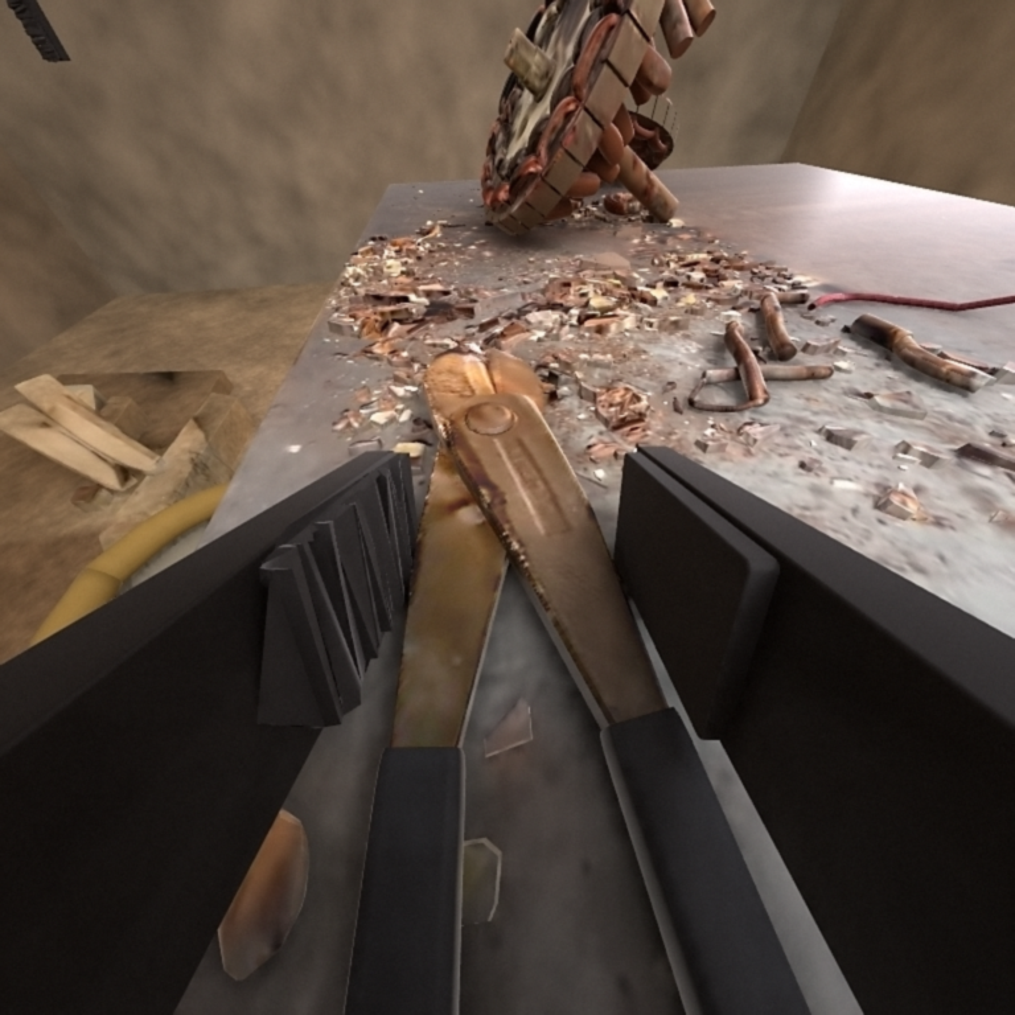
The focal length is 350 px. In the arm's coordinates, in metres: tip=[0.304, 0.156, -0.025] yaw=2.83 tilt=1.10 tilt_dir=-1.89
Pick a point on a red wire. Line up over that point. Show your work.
Red wire: pixel (925, 303)
Going straight down, the gripper lands at: (515, 523)
Offset right in the image ≈ 0.206 m
Offset up in the image ≈ 0.140 m
Image right, in the arm's axes = (cos(yaw), sin(yaw)) = (cos(2.83), sin(2.83)) = (-0.952, 0.307)
Image up, in the arm's axes = (-sin(yaw), cos(yaw)) = (-0.307, -0.952)
Move = offset right × image right + offset up × image up = 0.206 × (-0.952, 0.307) + 0.140 × (-0.307, -0.952) = (-0.239, -0.070) m
New position = tip + move = (0.304, 0.156) + (-0.239, -0.070) = (0.065, 0.086) m
Length of the move = √((-0.239)² + (-0.070)²) = 0.249 m
Lined up before the move (within 0.02 m)? 0.249 ≥ 0.02, so no
